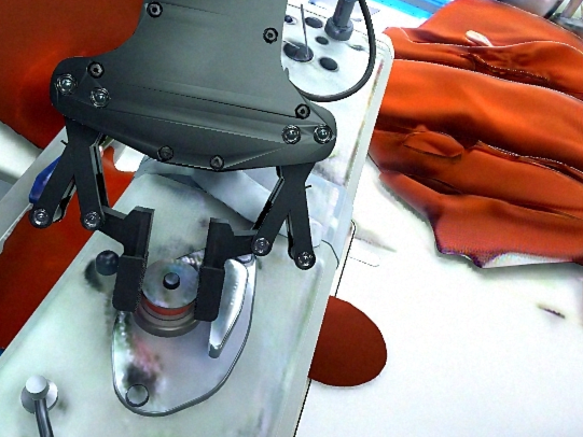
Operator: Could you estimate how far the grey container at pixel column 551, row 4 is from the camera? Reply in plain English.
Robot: Around 0.891 metres.
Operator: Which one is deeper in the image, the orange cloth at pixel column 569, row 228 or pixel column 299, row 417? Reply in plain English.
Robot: The orange cloth at pixel column 569, row 228, I'd say.
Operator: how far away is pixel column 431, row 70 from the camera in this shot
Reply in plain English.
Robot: Around 0.654 metres.
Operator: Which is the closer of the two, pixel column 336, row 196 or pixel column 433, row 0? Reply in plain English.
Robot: Pixel column 336, row 196, I think.
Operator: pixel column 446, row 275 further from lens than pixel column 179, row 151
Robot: yes
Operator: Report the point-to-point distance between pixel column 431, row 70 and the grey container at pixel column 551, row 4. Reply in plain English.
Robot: About 0.367 metres, straight-line.
